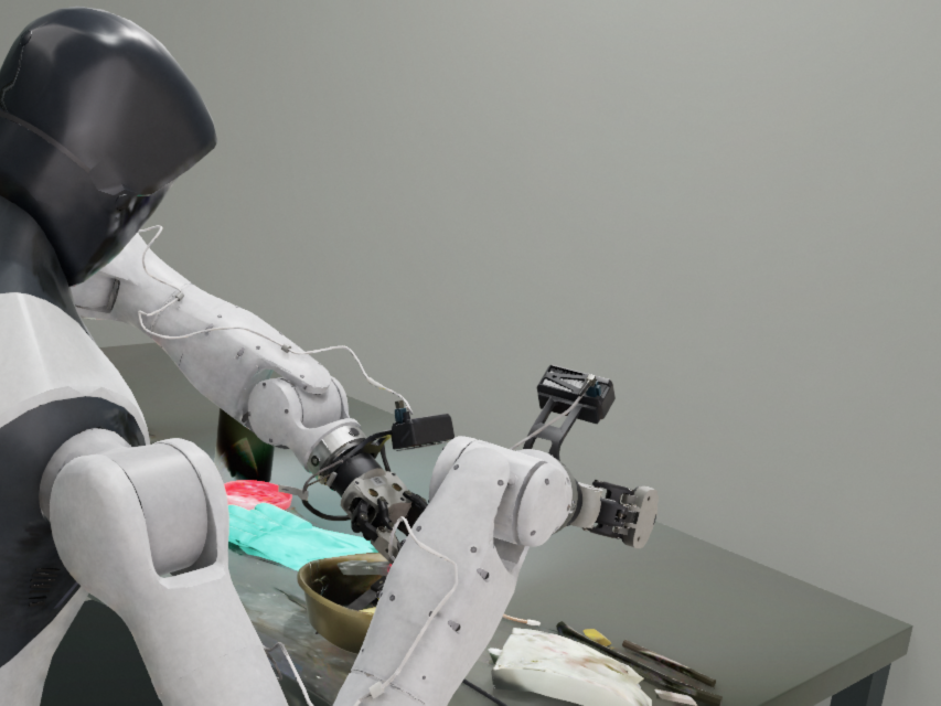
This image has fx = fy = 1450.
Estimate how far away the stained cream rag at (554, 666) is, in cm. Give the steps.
True span ≈ 16.9 cm
Edge pixels: (498, 656), (638, 682)
Span in pixels = sqrt((638 - 498)^2 + (682 - 656)^2) = 142 px
Distance from the camera = focal length * true span / span in pixels = 1450 * 16.9 / 142 = 172.6 cm
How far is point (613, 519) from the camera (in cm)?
136.2
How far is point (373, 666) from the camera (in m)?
1.160
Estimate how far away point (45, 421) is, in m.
1.249
